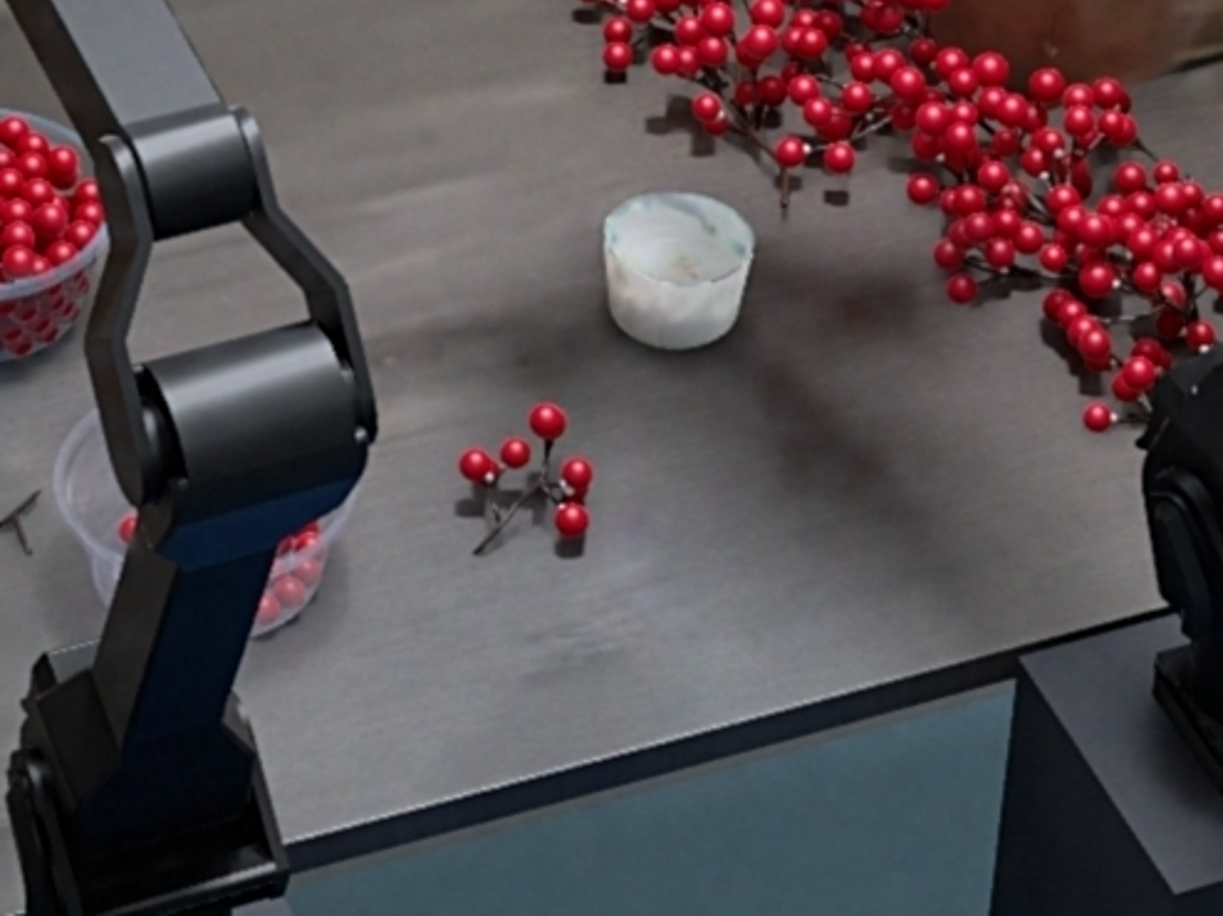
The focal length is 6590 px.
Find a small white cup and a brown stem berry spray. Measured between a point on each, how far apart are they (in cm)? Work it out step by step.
Small white cup: pixel (687, 290), depth ≈ 274.1 cm
Brown stem berry spray: pixel (575, 469), depth ≈ 265.8 cm
Gap in the image plane ≈ 8.0 cm
Depth gap = 274.1 - 265.8 = 8.3 cm
Total distance = sqrt(gap in the image plane^2 + depth gap^2) = sqrt(8.0^2 + 8.3^2) = 11.5 cm
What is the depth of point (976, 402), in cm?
274.9
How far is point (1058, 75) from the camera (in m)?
2.855
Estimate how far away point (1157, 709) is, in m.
2.620
